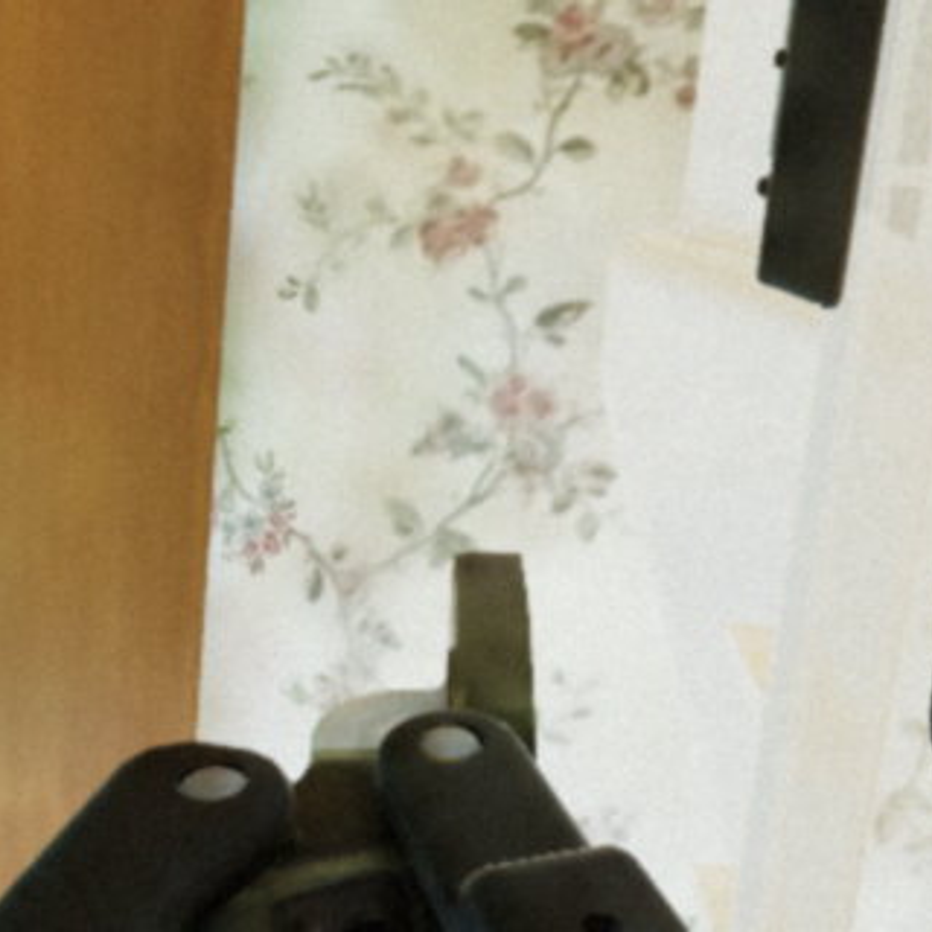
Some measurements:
> How far does the arm still need to advance before the fingertips are even with the point at x=318, y=589? Roughly is fine.
27 centimeters from the fingertips.
> lateral delta fingertips to the point at x=318, y=589
Roughly is fine.
I'd say 7 centimeters to the left.
> How far must I push the gripper forward so the fingertips line up with the point at x=575, y=158? Roughly is fine.
About 26 centimeters, forward only.
